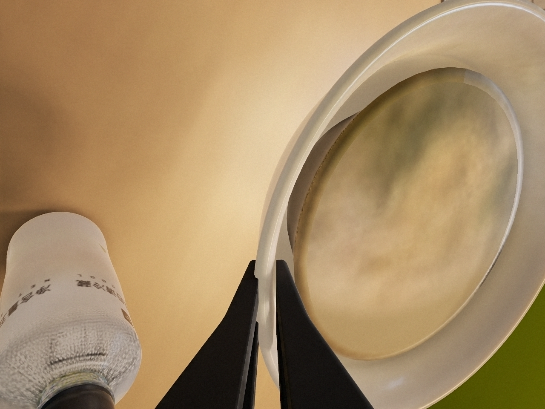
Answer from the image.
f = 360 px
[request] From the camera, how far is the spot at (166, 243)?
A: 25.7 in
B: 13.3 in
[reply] B
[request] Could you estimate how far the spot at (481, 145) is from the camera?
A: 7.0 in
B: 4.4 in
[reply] A
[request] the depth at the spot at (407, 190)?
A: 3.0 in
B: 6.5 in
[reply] B
